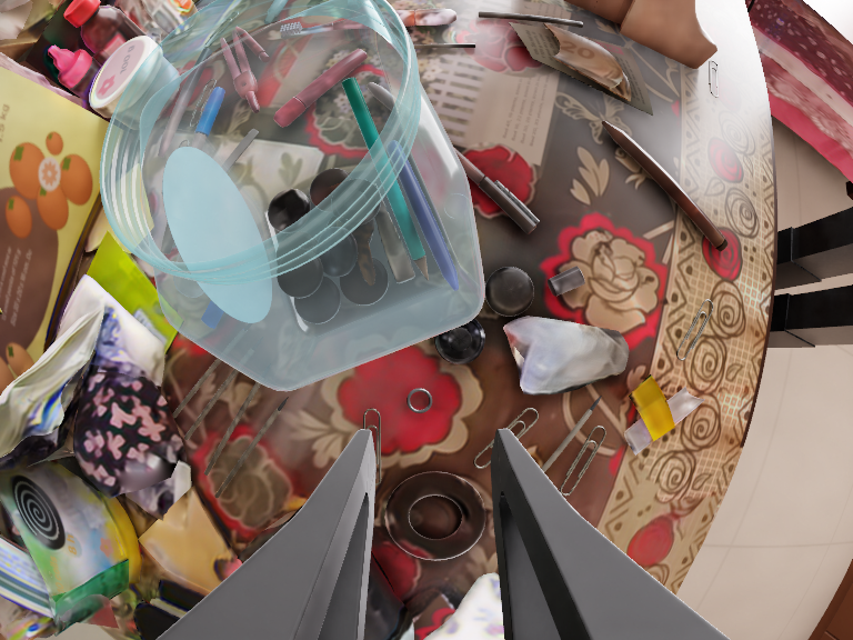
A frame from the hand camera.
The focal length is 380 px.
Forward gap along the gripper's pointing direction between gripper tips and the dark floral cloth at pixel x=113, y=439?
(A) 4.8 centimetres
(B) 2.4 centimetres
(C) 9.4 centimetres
(A) 4.8 centimetres
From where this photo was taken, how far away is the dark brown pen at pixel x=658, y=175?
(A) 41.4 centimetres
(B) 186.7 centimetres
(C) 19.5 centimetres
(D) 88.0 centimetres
(C) 19.5 centimetres
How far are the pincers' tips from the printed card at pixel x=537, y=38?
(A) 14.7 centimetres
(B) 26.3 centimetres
(B) 26.3 centimetres
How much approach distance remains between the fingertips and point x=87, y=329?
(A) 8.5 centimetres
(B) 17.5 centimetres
(A) 8.5 centimetres
